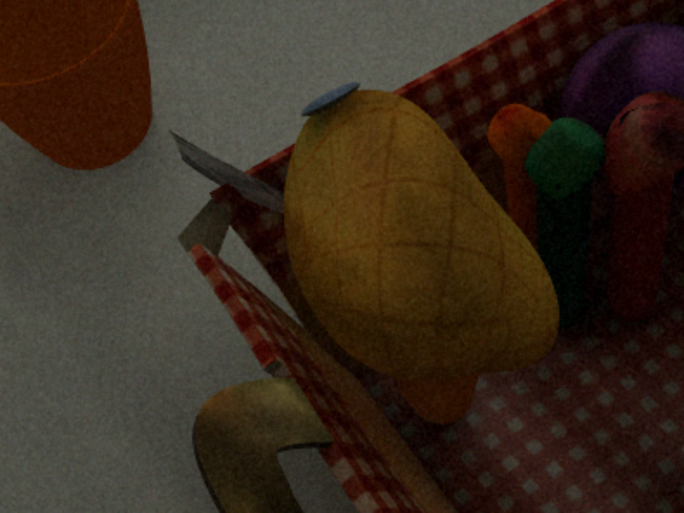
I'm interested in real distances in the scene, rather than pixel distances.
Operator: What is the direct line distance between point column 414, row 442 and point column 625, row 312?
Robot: Best guess: 90 mm.
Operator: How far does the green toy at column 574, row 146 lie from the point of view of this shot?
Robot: Looks like 346 mm.
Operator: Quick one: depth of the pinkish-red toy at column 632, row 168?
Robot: I'd estimate 337 mm.
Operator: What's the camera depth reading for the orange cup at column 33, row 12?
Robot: About 496 mm from the camera.
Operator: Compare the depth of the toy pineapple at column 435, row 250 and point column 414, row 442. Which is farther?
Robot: Point column 414, row 442 is farther.
